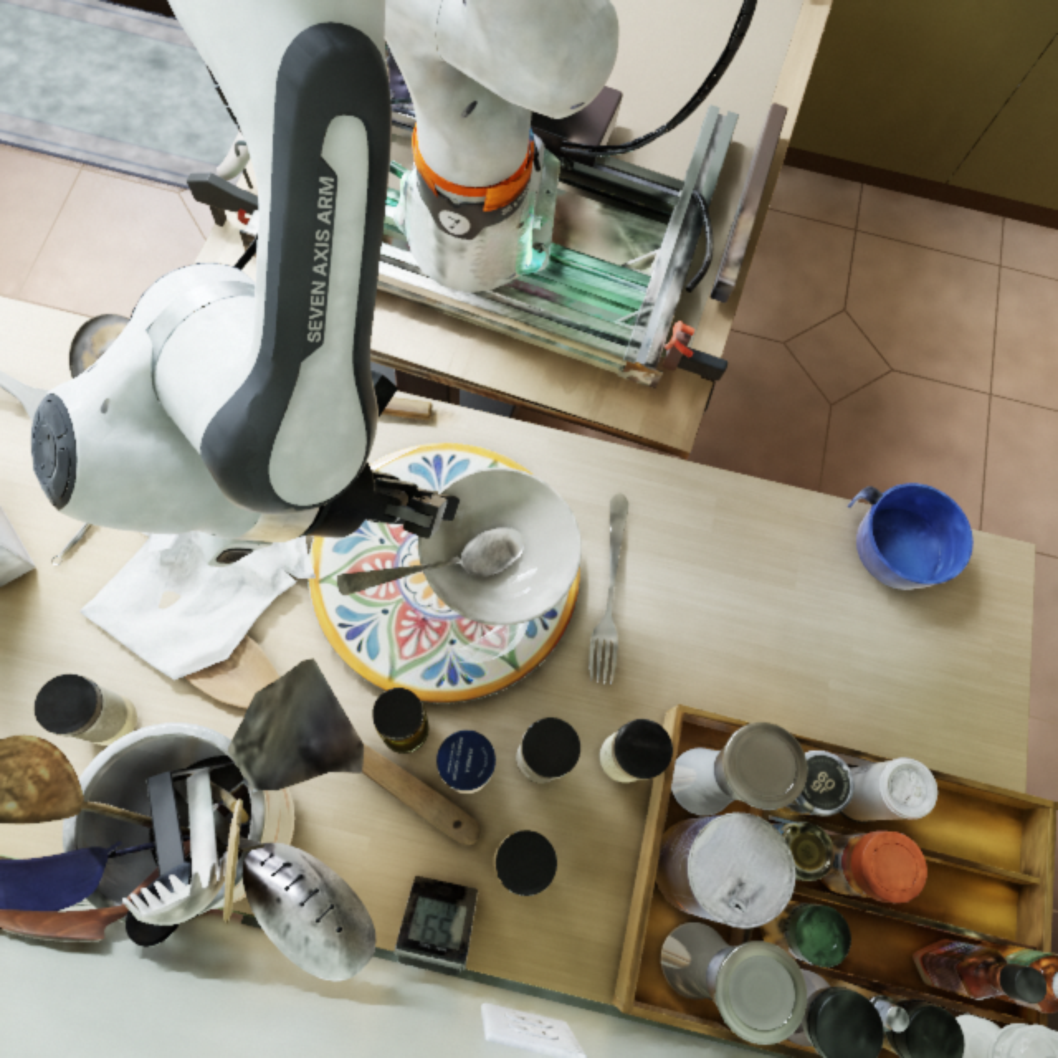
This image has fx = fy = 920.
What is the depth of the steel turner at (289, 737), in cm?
65.1
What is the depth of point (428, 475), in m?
0.944
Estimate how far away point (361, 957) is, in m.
0.588
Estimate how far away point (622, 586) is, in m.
0.936
